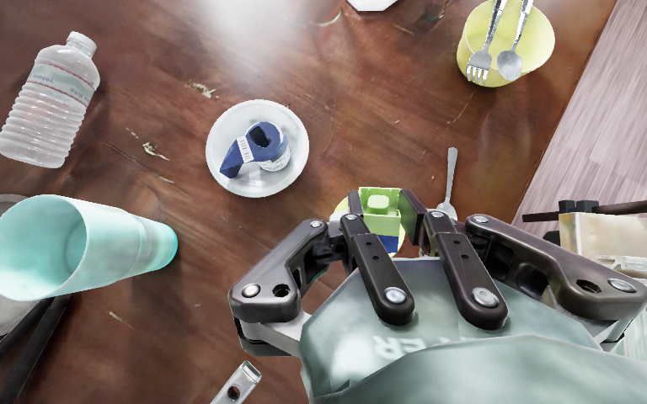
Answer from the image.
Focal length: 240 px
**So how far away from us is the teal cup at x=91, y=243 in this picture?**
7.9 inches

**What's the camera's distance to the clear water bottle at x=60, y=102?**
13.0 inches

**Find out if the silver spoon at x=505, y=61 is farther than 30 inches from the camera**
no

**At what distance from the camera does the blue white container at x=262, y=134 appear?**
12.8 inches

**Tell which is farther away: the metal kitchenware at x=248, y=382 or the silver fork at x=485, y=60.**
the silver fork

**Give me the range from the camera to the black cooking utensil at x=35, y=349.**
11.9 inches

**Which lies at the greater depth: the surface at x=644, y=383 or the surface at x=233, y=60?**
the surface at x=233, y=60

